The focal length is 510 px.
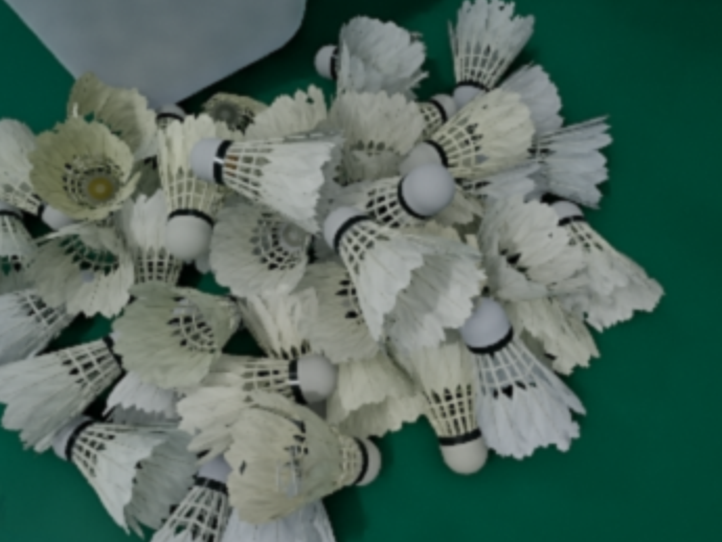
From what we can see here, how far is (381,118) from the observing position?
33.3 centimetres

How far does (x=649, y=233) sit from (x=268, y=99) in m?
0.306

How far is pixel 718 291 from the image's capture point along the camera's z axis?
351 millimetres

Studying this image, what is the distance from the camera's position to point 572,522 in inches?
12.02

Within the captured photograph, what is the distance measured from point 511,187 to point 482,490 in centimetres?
18.3

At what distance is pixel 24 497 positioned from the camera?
31.5cm

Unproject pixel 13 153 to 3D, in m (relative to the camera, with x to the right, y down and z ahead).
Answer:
(-0.245, -0.084, 0.352)

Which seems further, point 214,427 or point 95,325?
point 95,325

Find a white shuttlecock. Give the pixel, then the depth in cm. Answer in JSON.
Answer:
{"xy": [419, 260], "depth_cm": 22.0}

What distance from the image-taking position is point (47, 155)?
311mm

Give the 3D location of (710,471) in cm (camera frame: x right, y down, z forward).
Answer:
(20.5, 11.7, 31.3)

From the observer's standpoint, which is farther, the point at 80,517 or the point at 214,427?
the point at 80,517

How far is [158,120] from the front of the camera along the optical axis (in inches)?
14.93

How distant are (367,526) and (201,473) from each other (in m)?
0.100

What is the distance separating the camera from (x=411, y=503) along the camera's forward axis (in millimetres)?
310

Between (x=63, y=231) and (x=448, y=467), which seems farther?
(x=448, y=467)

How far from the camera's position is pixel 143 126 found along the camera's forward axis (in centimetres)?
37.0

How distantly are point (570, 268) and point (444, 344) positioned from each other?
83 mm
